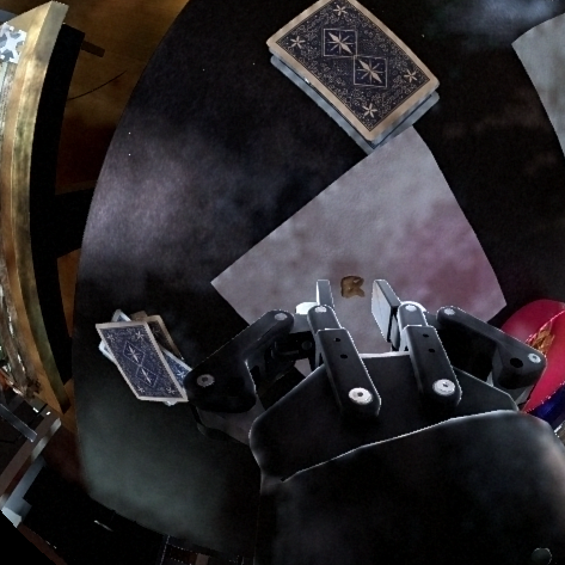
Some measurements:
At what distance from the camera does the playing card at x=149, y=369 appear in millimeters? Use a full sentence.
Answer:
By my estimate, the playing card at x=149, y=369 is 218 mm from the camera.
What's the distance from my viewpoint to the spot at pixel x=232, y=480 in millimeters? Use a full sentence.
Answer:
Along the camera's viewing axis, the spot at pixel x=232, y=480 is 316 mm out.
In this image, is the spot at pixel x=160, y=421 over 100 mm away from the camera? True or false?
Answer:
True
